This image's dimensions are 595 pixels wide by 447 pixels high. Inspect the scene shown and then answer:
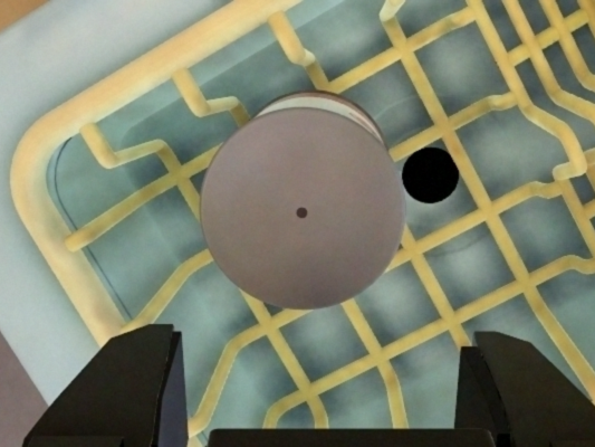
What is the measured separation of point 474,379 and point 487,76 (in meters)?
0.125

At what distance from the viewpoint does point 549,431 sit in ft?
0.400

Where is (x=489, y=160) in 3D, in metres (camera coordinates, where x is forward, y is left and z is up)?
(0.244, -0.058, 0.019)

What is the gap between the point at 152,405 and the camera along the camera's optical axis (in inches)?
5.06

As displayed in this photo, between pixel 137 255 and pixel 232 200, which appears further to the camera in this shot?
pixel 137 255

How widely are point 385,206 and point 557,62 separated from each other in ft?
0.298

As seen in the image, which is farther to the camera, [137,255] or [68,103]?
[137,255]

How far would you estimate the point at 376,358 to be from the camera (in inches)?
9.86

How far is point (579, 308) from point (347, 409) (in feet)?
0.258

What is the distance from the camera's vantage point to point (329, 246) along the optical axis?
0.595 feet

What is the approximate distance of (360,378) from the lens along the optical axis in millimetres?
261

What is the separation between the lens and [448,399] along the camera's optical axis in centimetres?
23.7

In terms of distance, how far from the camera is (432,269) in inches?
9.92

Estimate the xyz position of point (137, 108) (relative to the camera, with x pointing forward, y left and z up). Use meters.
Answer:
(0.216, 0.042, 0.030)

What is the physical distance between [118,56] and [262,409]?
123 millimetres

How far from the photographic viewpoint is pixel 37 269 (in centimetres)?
20.2

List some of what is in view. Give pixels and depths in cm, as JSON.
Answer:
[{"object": "yellow dish rack", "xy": [113, 95], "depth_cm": 18.4}]

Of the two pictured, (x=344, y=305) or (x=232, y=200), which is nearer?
(x=232, y=200)
